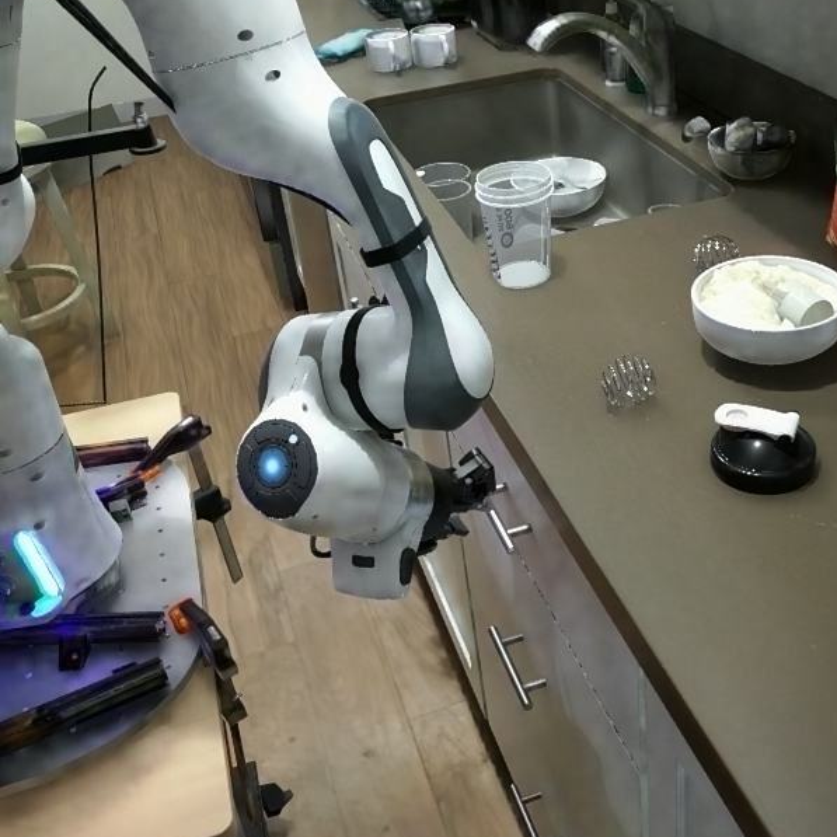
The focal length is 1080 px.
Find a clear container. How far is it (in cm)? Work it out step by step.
Pixel: (516, 265)
Edges: (514, 161), (514, 288)
Size in pixels = 288 - 161 = 127 px
Physical size ≈ 15.5 cm
Distance = focal length · physical size / size in pixels = 1080 · 15.5 / 127 = 131.8 cm
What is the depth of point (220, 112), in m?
0.727
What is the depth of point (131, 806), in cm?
84.7
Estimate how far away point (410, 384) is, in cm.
79.1
